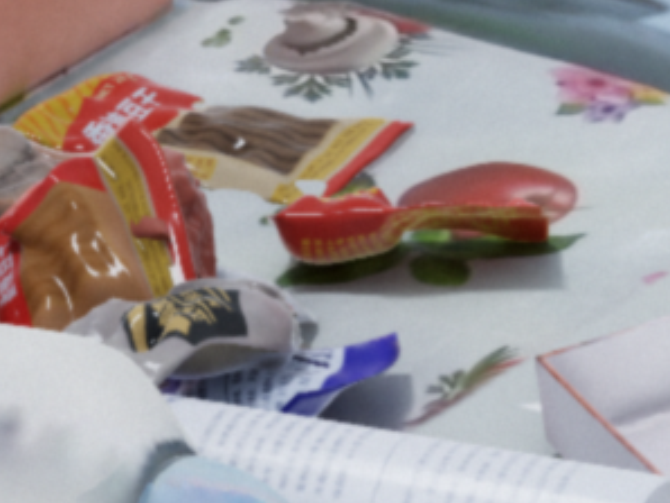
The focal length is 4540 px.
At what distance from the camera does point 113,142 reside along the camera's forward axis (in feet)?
5.08

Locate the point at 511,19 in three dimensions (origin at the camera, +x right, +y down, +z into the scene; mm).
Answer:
(69, -91, 1773)

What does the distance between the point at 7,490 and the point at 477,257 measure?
0.36 metres

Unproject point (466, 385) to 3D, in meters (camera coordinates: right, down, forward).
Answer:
(0.044, 0.045, 1.525)

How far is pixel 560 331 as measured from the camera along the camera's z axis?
1555mm

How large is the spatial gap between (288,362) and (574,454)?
106 millimetres

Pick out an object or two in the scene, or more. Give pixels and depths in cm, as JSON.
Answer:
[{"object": "red packet", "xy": [345, 216], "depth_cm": 157.6}, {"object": "grey snack packet", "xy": [207, 346], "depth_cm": 145.0}]

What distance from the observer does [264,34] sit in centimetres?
179.2

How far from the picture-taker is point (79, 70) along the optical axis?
178.6 centimetres

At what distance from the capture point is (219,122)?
170.3 centimetres

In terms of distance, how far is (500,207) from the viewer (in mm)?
1572

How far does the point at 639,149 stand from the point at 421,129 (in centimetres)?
9.0

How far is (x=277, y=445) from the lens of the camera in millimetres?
1376

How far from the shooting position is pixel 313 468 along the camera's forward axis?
4.485 feet

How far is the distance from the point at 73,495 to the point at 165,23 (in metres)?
0.56
